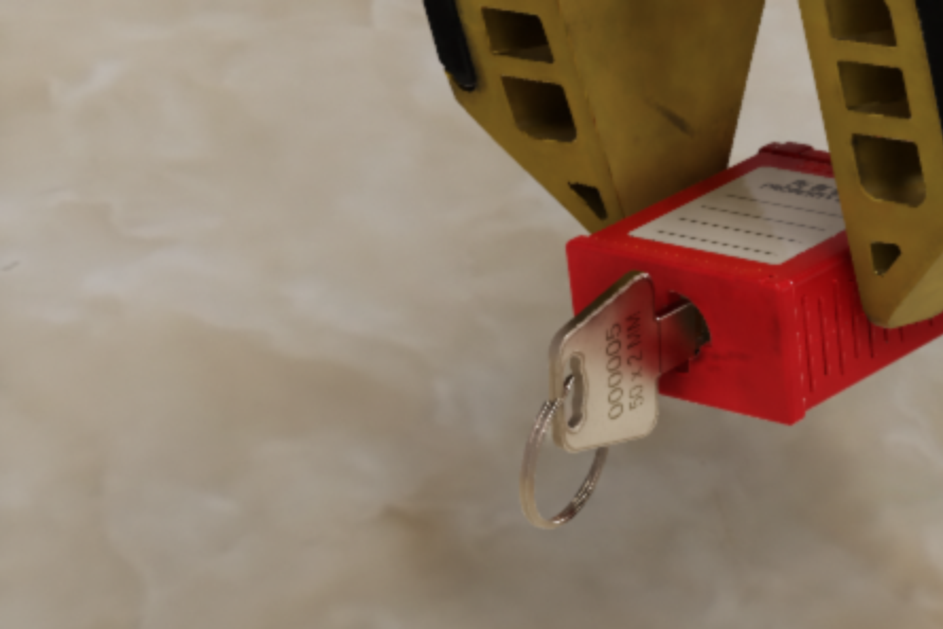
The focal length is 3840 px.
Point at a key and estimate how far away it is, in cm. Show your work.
Location: (605, 407)
Edge pixels: (525, 514), (654, 295)
Size in pixels = sqrt((654 - 525)**2 + (514 - 295)**2) = 254 px
Actual size ~ 3.4 cm
Depth = focal length * actual size / size in pixels = 3840 * 3.4 / 254 = 51.4 cm
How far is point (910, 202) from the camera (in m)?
0.50
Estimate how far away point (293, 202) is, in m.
0.71
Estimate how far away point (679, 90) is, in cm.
53.8
